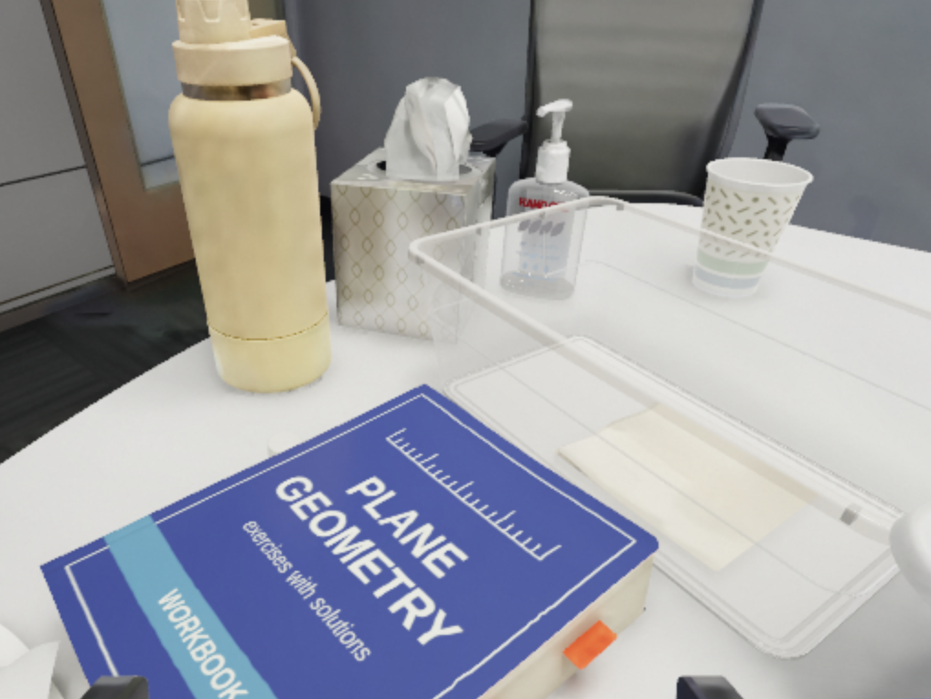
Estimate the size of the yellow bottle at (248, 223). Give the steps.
Physical size ~ 20.8 cm
Edges: (237, 86), (263, 393)
Size in pixels = sqrt((263 - 237)**2 + (393 - 86)**2) = 308 px
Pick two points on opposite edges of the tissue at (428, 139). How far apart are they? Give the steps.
Physical size ~ 8.5 cm
Edges: (428, 76), (428, 175)
Size in pixels = 175 - 76 = 99 px
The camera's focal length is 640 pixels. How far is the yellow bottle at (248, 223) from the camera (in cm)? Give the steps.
Depth = focal length * physical size / size in pixels = 640 * 20.8 / 308 = 43.2 cm
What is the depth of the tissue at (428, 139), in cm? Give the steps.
Depth = focal length * physical size / size in pixels = 640 * 8.5 / 99 = 54.9 cm
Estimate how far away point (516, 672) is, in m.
0.262
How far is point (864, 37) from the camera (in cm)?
143.9
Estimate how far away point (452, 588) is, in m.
0.291
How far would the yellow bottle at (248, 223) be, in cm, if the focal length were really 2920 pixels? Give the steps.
Depth = focal length * physical size / size in pixels = 2920 * 20.8 / 308 = 197.2 cm
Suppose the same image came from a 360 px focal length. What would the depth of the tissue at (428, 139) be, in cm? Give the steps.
Depth = focal length * physical size / size in pixels = 360 * 8.5 / 99 = 30.9 cm
